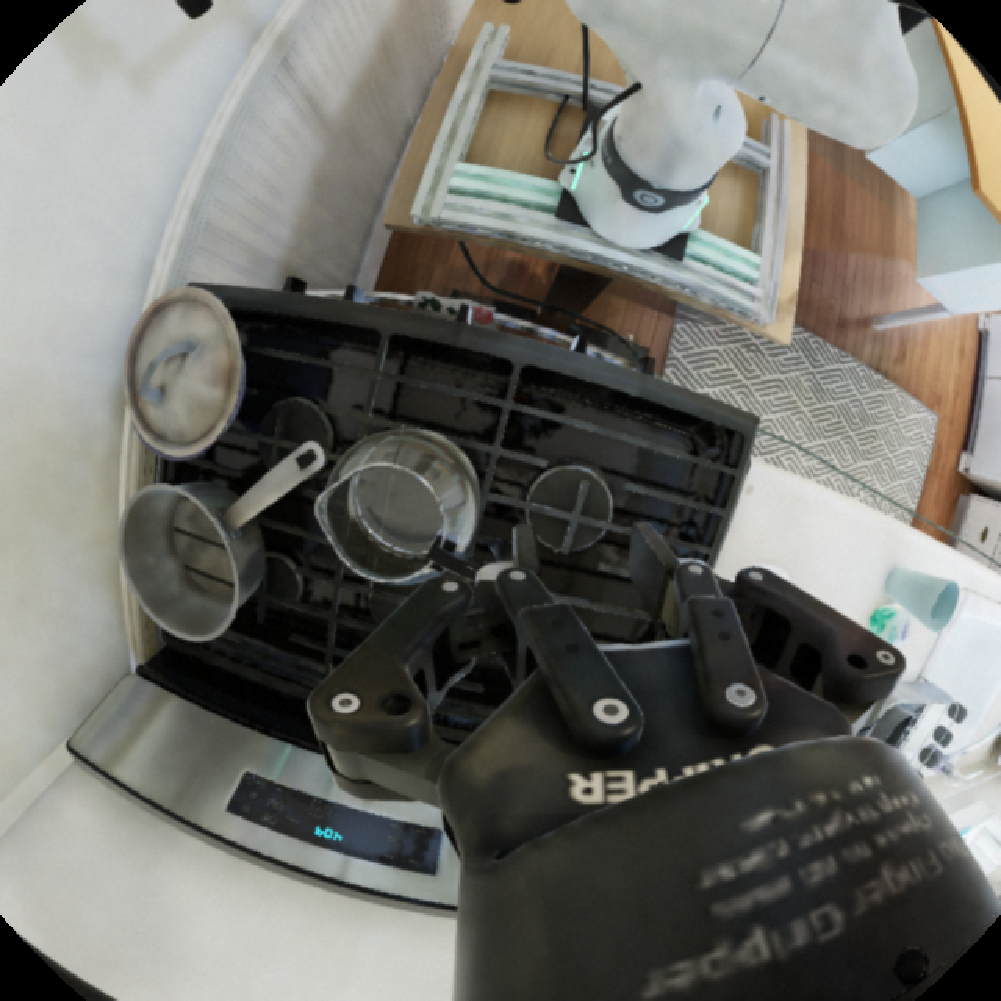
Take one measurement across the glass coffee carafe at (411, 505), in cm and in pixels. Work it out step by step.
Physical size ≈ 14.6 cm
Endpoints: (314, 511), (479, 502)
Size in pixels = √((479 − 314)² + (511 − 502)²) = 165 px
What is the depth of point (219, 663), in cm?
54.2
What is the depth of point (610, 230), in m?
0.455
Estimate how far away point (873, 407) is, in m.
1.372
